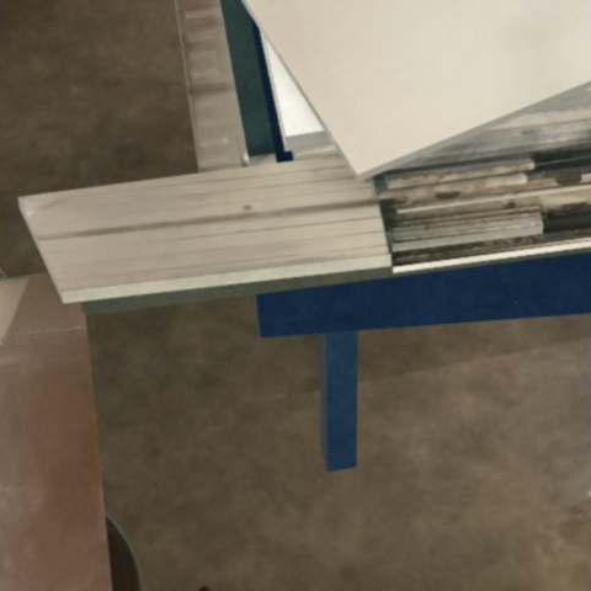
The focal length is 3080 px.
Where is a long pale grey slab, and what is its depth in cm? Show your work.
Position in the image: (281, 227)
Edge pixels: (38, 247), (380, 208)
Apparent size = sqrt((380 - 38)^2 + (247 - 208)^2) = 344 px
Actual size: about 49.8 cm
Depth = focal length * actual size / apparent size = 3080 * 49.8 / 344 = 445.9 cm
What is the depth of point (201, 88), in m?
4.634
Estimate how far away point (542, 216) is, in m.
4.508
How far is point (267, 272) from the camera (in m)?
4.415
